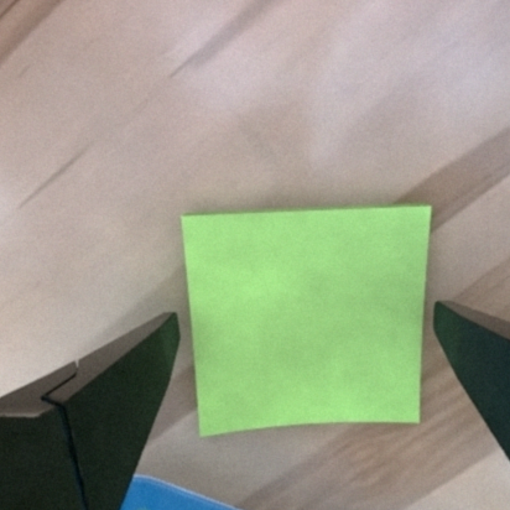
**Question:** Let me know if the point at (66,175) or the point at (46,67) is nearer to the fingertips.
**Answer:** point at (66,175)

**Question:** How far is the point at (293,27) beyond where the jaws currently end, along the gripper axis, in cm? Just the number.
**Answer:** 0.7

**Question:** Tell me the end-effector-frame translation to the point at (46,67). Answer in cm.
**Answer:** left 7.5; up 7.8; forward 0.6

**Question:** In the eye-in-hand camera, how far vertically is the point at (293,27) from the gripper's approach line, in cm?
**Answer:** up 8.8

